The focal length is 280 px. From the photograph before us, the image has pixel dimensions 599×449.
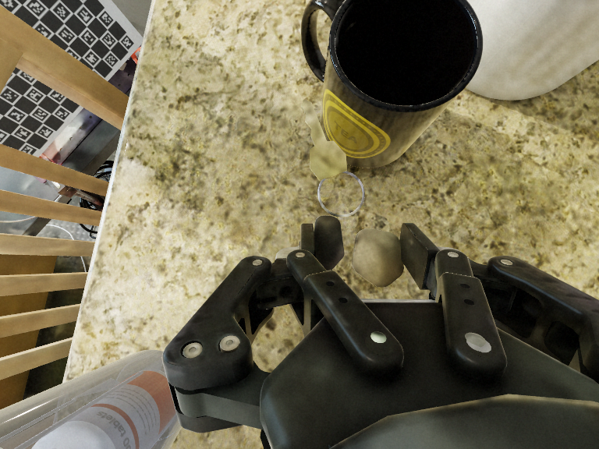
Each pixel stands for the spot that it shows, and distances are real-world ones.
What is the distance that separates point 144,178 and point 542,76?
0.334 metres

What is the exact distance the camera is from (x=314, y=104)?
256 mm

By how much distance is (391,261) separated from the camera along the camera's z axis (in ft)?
0.545

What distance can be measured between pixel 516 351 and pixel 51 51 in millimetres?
417

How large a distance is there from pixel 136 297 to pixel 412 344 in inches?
9.31

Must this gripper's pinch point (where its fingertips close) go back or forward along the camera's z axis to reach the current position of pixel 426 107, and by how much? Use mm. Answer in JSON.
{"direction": "back", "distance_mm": 20}

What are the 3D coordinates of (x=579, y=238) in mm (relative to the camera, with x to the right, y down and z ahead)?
(229, 12, 238)

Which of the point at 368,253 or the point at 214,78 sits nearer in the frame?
the point at 368,253

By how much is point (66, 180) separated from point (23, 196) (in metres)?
0.049

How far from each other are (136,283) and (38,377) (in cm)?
147.0

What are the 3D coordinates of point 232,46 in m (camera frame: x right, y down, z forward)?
(-0.064, -0.170, 0.264)

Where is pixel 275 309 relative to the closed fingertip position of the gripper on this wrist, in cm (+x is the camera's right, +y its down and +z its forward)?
(-5.4, 6.4, 6.3)

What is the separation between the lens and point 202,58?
263mm

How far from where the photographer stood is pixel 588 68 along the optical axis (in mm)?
256

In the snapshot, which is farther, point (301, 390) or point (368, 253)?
point (368, 253)

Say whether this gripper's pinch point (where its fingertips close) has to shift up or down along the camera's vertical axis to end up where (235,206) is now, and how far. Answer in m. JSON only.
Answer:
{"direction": "up", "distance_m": 0.023}

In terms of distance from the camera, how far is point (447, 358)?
0.075 meters

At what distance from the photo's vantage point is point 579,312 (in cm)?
9.0

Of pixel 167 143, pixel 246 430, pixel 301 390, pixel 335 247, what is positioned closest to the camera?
pixel 301 390

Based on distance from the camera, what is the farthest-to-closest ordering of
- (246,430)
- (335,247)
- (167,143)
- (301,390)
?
(167,143), (246,430), (335,247), (301,390)

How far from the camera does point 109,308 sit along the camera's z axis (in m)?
0.236

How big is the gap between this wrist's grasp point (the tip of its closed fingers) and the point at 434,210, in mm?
110

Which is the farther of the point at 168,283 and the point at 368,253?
the point at 168,283

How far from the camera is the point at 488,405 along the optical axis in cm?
3.8

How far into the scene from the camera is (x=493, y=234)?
239mm

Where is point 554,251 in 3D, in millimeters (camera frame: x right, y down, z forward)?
(208, 22, 237)

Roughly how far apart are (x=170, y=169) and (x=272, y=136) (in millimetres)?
98
